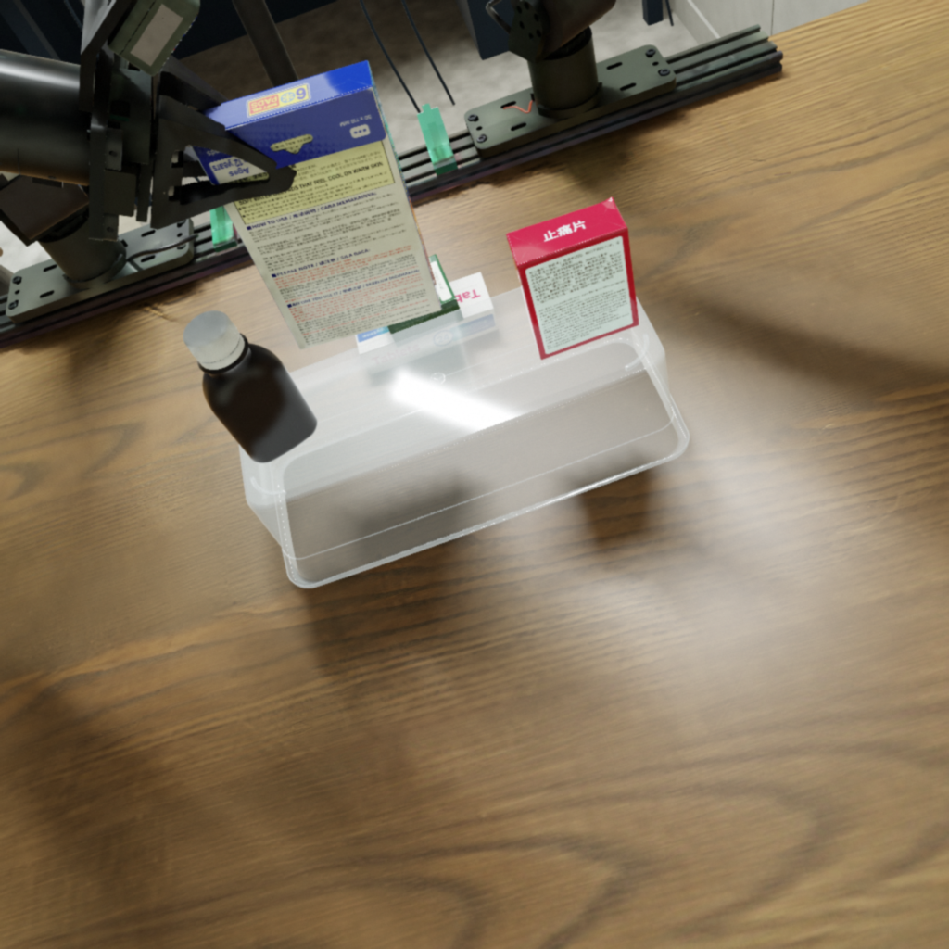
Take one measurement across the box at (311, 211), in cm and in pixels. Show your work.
Real size: about 10.2 cm
Edges: (239, 234), (405, 183)
Size in the image = sqrt((405 - 239)^2 + (234 - 183)^2) = 174 px
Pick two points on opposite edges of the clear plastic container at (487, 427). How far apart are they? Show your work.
Real size: about 29.3 cm
Edges: (246, 499), (664, 349)
Size in the image = sqrt((664 - 246)^2 + (499 - 349)^2) = 444 px
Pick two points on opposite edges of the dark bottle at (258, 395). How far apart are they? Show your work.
Real size: about 5.2 cm
Edges: (220, 421), (289, 375)
Size in the image = sqrt((289 - 220)^2 + (421 - 375)^2) = 83 px
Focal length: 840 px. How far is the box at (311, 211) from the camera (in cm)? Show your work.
Depth = focal length * real size / size in the image = 840 * 10.2 / 174 = 49.2 cm
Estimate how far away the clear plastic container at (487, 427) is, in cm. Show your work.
Depth = focal length * real size / size in the image = 840 * 29.3 / 444 = 55.4 cm
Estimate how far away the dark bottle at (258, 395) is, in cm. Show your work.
Depth = focal length * real size / size in the image = 840 * 5.2 / 83 = 52.6 cm
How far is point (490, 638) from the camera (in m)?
0.577
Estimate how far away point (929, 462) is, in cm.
57.0
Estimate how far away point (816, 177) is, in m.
0.737
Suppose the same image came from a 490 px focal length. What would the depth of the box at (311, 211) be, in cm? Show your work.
Depth = focal length * real size / size in the image = 490 * 10.2 / 174 = 28.7 cm
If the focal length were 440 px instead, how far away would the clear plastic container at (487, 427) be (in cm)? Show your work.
Depth = focal length * real size / size in the image = 440 * 29.3 / 444 = 29.0 cm
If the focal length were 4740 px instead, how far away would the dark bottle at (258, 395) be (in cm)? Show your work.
Depth = focal length * real size / size in the image = 4740 * 5.2 / 83 = 297.0 cm
